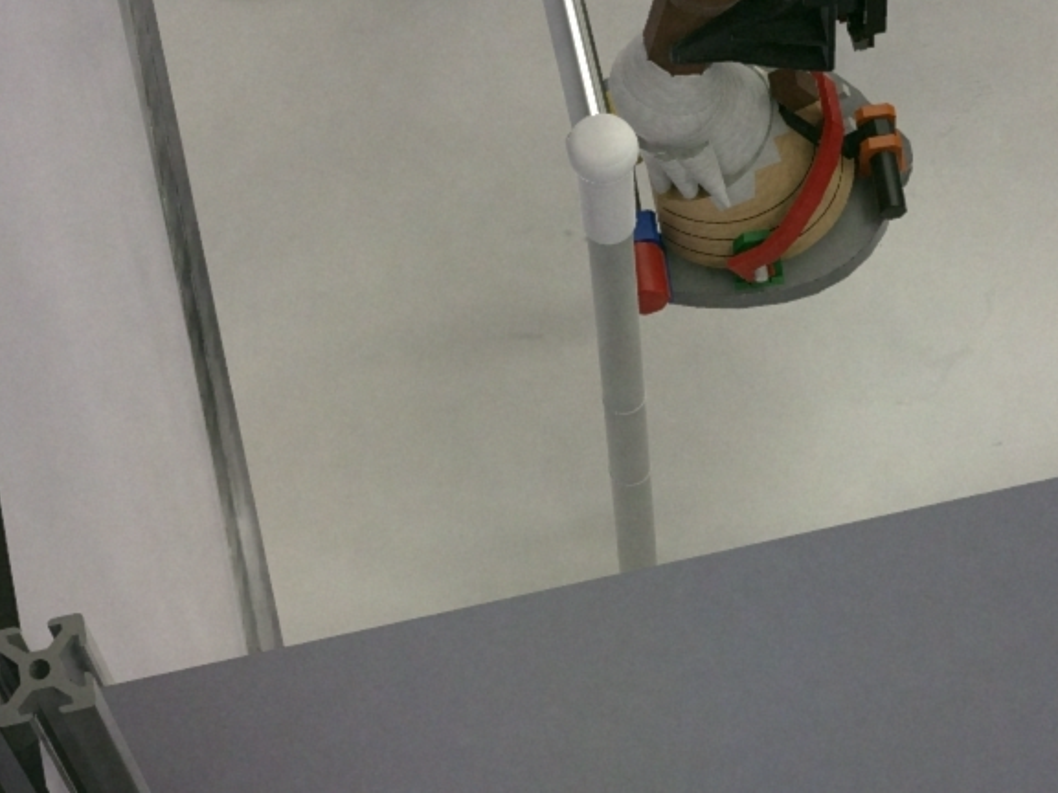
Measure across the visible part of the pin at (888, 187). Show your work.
Real span ≈ 3.6 cm
Opposite edges: (881, 152), (894, 218)
Span in the image = √((894 − 881)² + (218 − 152)²) = 67 px
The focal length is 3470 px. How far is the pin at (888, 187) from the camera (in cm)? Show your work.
Depth = focal length × real span / span in the image = 3470 × 3.6 / 67 = 186.4 cm
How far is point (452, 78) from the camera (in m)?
2.177
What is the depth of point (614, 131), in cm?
150.7
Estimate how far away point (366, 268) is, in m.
2.118
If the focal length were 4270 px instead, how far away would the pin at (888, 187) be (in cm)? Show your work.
Depth = focal length × real span / span in the image = 4270 × 3.6 / 67 = 229.4 cm
